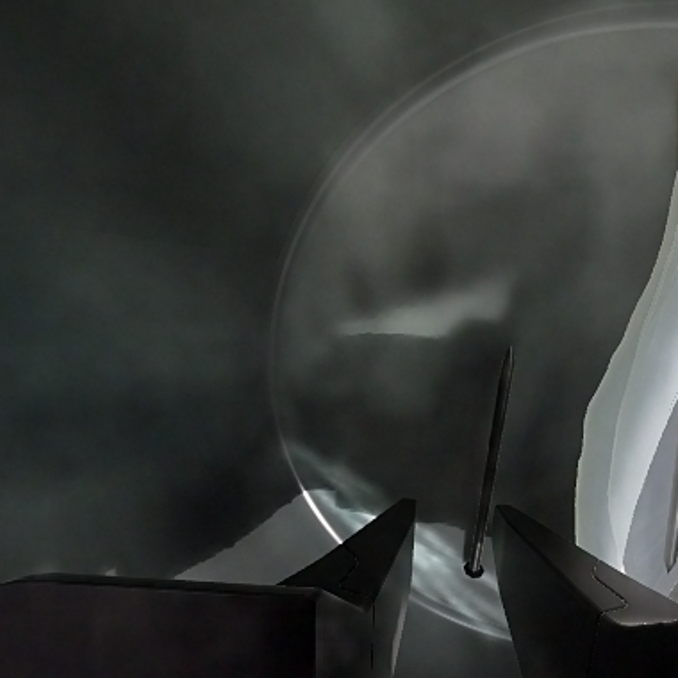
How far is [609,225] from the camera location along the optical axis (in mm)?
76

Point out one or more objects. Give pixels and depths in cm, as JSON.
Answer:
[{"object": "loose nail", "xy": [486, 489], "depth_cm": 9.6}]

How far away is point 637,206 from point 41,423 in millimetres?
128

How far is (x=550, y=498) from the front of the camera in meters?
0.09

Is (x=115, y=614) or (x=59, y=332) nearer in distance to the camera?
(x=115, y=614)

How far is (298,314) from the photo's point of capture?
4.46 inches

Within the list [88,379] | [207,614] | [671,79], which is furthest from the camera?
[88,379]

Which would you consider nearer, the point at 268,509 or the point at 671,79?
the point at 671,79

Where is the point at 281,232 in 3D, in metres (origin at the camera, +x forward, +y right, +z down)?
(0.106, -0.010, -0.024)

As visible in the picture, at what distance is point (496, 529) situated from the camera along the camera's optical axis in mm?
83

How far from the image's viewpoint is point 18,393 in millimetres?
87

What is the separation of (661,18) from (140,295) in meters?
0.11

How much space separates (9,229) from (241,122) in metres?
0.04

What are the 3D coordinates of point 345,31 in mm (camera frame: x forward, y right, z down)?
(78, 4, -51)

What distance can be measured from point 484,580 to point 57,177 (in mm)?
139

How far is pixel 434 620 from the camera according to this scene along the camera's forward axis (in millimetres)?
116

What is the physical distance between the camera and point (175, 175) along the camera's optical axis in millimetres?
87

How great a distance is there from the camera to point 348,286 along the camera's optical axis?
105mm
